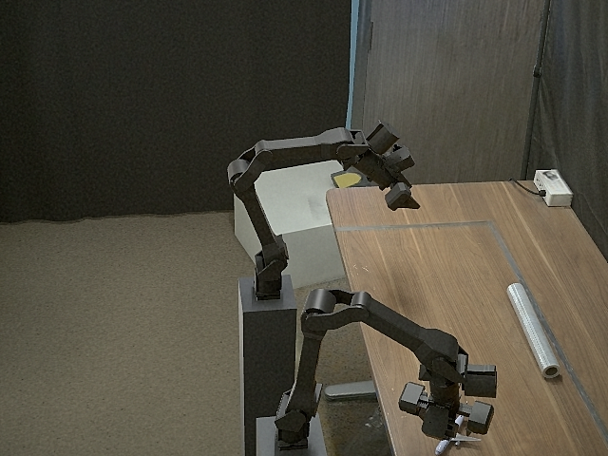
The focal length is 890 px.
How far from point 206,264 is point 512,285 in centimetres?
179.1

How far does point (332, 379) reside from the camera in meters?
3.305

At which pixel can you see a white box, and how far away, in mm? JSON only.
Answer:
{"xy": [545, 184], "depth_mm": 2722}

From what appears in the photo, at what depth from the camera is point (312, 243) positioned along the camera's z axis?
3.603m

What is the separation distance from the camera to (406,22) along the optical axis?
377.2 cm

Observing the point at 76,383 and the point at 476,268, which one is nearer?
the point at 476,268

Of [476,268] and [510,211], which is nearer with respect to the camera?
[476,268]

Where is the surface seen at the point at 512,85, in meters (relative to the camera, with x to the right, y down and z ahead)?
(0.937, -0.643, 4.016)

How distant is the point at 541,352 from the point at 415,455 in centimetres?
43.4

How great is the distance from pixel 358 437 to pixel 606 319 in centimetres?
109.8

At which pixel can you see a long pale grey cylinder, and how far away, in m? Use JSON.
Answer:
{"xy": [538, 353], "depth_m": 2.135}

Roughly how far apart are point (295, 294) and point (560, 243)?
4.576ft

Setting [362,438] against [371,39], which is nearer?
[362,438]

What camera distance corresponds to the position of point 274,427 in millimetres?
1971

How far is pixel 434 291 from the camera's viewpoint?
2.368m

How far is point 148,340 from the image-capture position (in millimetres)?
3446

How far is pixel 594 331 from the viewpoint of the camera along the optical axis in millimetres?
2257

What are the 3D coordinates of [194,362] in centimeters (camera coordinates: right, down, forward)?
(-41.2, 50.5, 335.6)

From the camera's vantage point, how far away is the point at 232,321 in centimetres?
354.9
